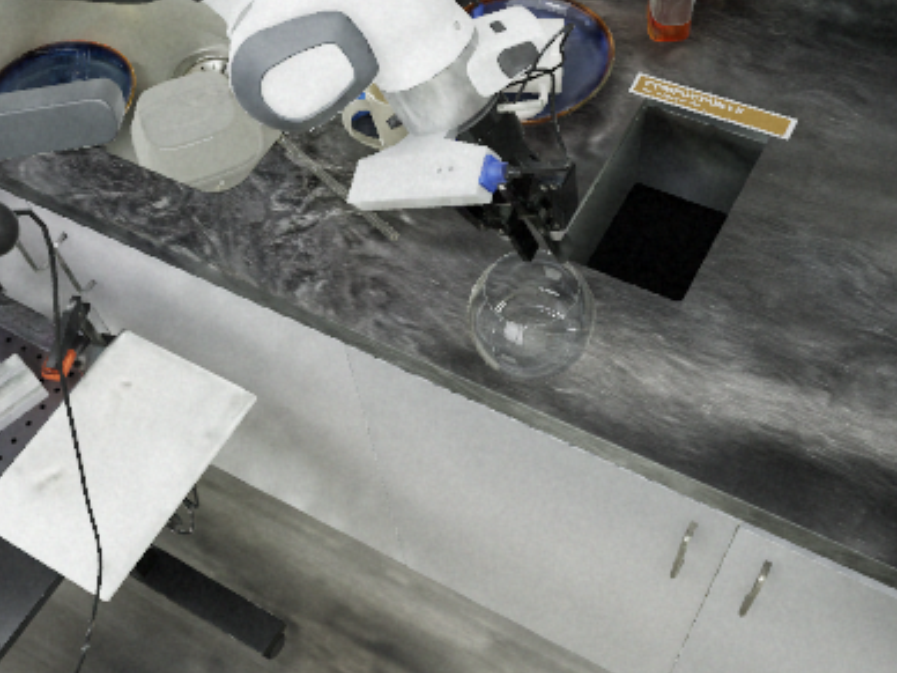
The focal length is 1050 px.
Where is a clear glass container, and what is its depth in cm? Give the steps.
Position in the image: (528, 322)
Edges: (485, 361), (576, 270)
Size in pixels = sqrt((576 - 485)^2 + (361 - 270)^2) = 129 px
Real size: about 12.3 cm
Depth = focal length * real size / size in pixels = 1050 * 12.3 / 129 = 100.1 cm
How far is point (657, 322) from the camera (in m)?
1.068
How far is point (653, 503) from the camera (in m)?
1.077
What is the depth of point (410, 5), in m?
0.744
